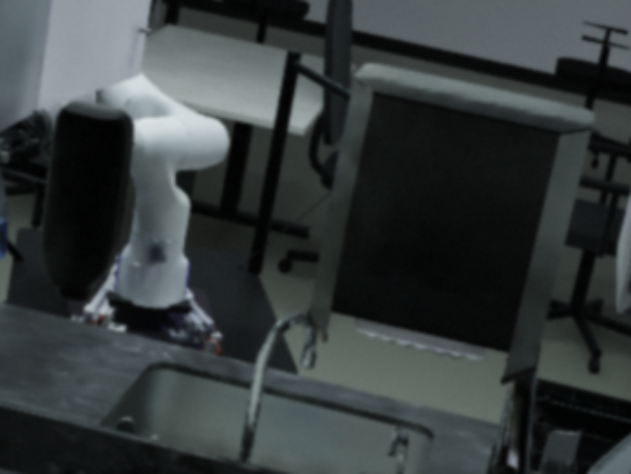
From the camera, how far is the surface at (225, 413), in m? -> around 2.86m
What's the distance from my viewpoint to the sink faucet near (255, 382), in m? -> around 2.33m
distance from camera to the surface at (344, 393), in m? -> around 2.87m
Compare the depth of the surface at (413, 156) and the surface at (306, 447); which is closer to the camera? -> the surface at (413, 156)
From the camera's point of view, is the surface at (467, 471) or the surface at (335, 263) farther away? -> the surface at (467, 471)
